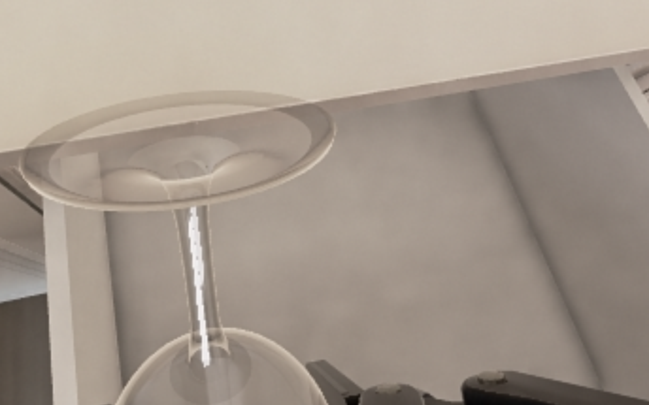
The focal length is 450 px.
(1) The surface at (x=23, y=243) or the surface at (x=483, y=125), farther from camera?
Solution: The surface at (x=483, y=125).
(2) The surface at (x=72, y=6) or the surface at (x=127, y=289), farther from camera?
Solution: The surface at (x=127, y=289).
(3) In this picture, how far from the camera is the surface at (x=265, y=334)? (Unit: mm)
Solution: 341 mm.
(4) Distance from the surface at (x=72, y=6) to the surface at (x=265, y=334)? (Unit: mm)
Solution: 257 mm.
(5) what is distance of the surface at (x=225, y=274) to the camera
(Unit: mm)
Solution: 341 mm.
